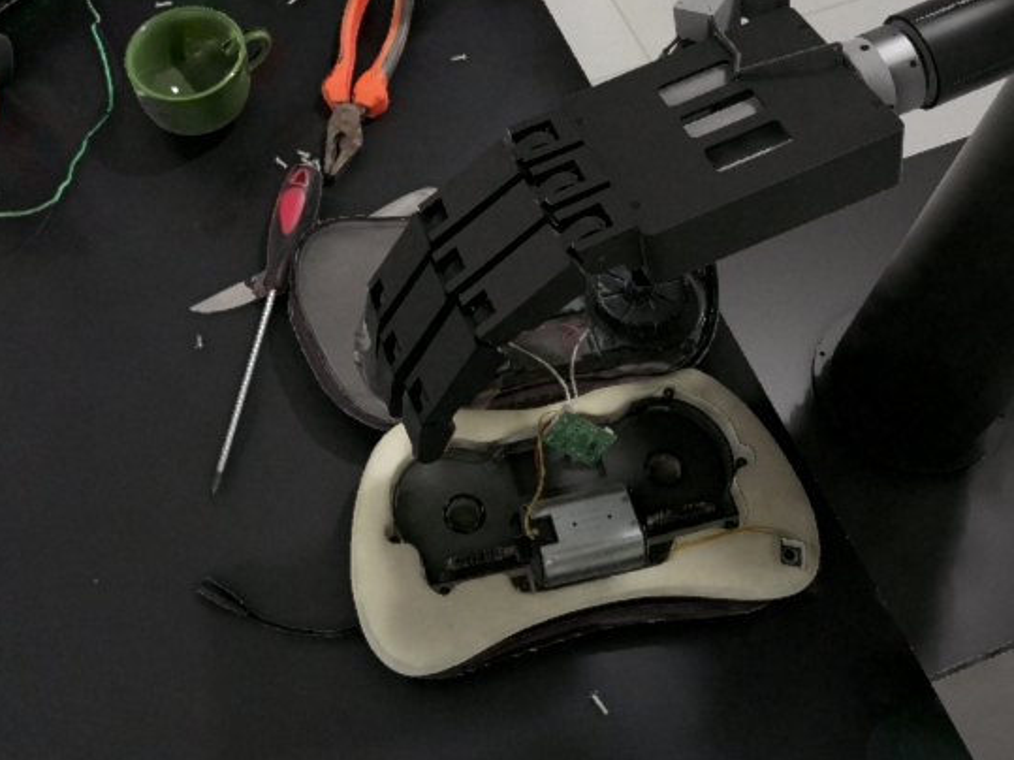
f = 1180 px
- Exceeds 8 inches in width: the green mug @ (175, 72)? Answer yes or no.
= No.
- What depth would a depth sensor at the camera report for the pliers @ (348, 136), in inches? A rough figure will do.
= 37
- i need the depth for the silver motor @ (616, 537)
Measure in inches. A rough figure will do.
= 28
